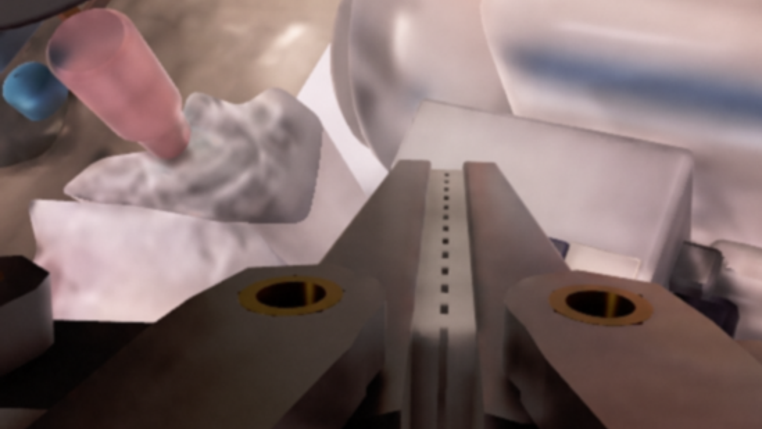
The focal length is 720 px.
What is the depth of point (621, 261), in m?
0.13
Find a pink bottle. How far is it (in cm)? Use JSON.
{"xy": [86, 57], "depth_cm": 27.6}
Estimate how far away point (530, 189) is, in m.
0.14
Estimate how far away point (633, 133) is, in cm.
13.7
